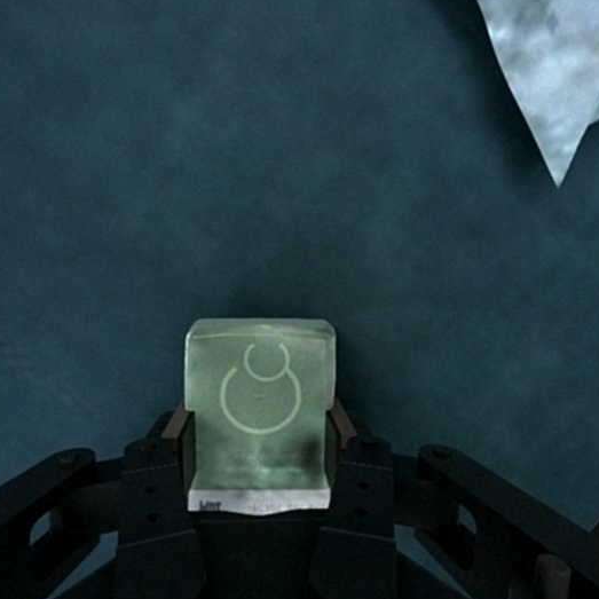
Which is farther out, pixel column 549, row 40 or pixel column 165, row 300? Pixel column 165, row 300
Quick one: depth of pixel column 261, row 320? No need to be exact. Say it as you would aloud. Fifteen centimetres
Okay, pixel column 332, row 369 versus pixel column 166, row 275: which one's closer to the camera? Pixel column 332, row 369
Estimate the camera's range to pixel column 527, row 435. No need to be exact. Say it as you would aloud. Eighteen centimetres
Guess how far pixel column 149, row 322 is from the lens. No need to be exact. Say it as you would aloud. Sixteen centimetres
